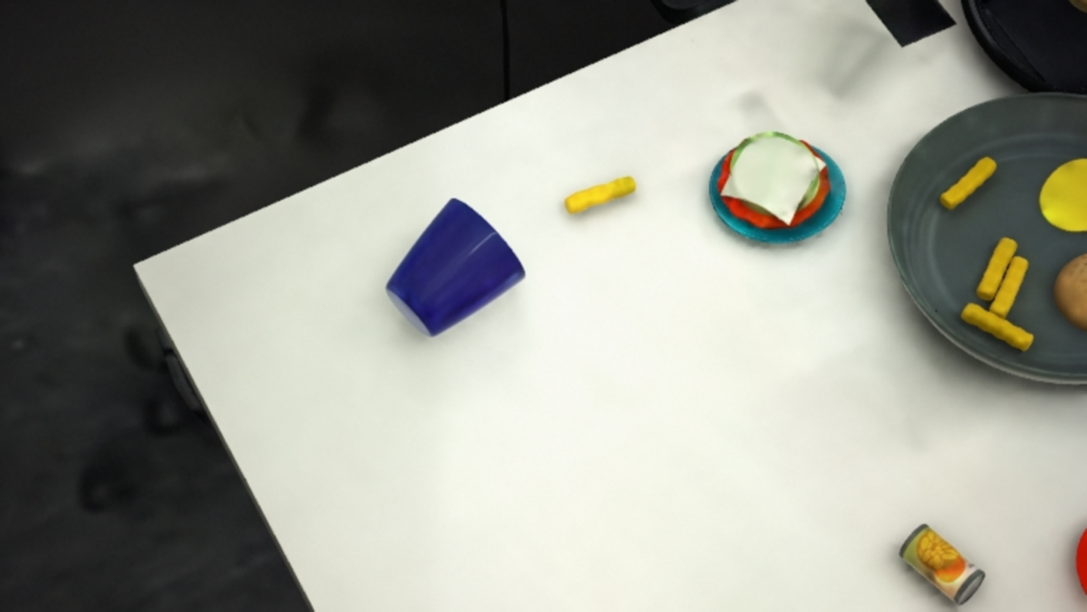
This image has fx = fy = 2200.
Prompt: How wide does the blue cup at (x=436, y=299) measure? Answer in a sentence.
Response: My estimate is 0.09 m.

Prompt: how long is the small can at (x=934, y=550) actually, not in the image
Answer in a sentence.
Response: My estimate is 0.06 m.

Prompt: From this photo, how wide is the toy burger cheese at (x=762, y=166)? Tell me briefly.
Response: 0.06 m wide.

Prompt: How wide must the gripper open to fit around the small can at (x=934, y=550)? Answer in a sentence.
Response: It's about 0.03 m across.

